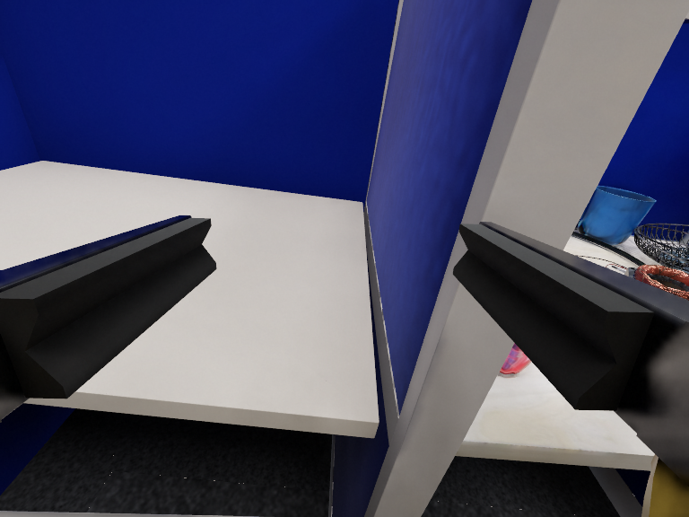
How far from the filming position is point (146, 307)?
7.8 cm

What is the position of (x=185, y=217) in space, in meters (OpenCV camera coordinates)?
(-0.057, -0.015, 0.109)

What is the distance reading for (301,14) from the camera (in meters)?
0.603

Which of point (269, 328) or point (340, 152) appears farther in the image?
point (340, 152)

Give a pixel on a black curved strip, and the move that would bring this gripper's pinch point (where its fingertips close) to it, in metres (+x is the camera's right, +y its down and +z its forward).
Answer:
(606,245), offset (0.618, -0.020, 0.577)

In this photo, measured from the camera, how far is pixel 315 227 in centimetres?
61.1

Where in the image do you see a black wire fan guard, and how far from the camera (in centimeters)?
(686,256), 64.1 centimeters

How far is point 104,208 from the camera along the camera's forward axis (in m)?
0.566

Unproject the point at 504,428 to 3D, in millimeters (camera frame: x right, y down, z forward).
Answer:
(147, 156, 279)

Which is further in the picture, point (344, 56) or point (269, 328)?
point (344, 56)

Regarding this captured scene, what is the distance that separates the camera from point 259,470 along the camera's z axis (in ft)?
2.887

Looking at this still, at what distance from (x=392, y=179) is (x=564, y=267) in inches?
15.37

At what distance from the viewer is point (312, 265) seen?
484 mm

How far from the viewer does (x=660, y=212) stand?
0.786m

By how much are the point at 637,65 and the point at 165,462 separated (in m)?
1.179

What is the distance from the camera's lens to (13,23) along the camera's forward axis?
2.045ft

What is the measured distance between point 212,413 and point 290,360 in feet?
0.272

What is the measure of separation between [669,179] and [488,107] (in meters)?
0.933

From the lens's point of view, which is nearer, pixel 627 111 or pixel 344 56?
pixel 627 111
